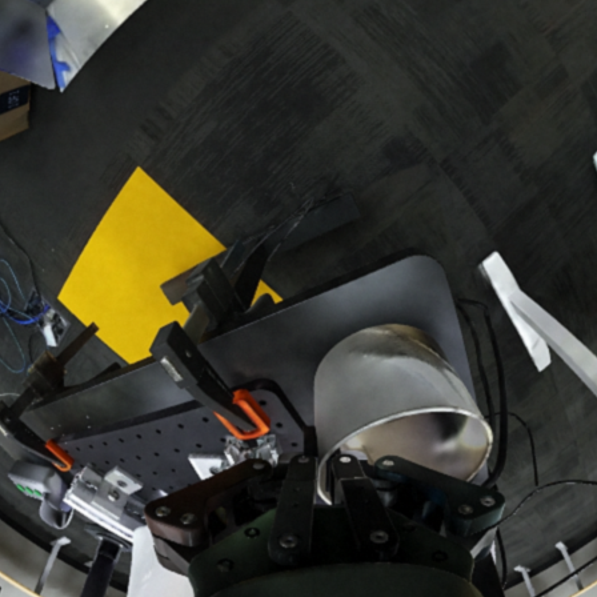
whats closer to the camera the spot at (59,368) or the spot at (109,443)
Use a full sentence.
Of the spot at (59,368) and the spot at (109,443), the one in front from the camera's view is the spot at (109,443).
How far does the spot at (9,312) lie from the point of view of this shot? Use a full sentence.
The spot at (9,312) appears at a camera distance of 105.9 centimeters.
Say the depth of the spot at (336,561). Use a full sentence.
The distance between the camera and the spot at (336,561) comes out to 7.6 centimeters.
